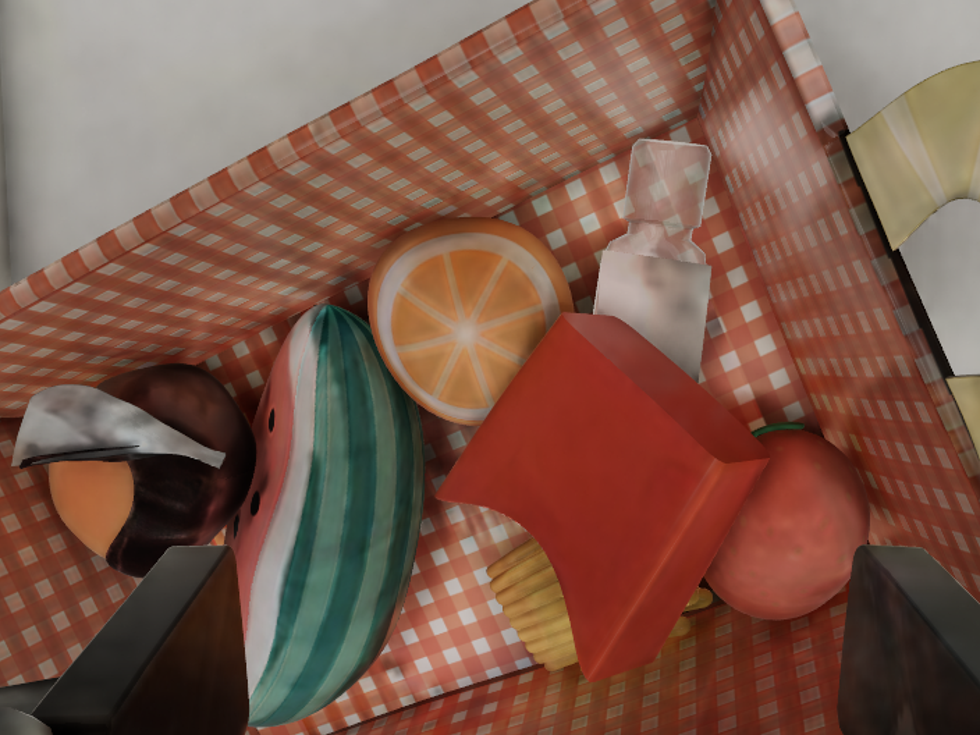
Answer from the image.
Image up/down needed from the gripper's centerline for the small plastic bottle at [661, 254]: Up.
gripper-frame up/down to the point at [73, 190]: 3 centimetres up.
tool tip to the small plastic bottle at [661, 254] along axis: 18 centimetres.
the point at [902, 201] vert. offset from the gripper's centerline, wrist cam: 4 centimetres up.
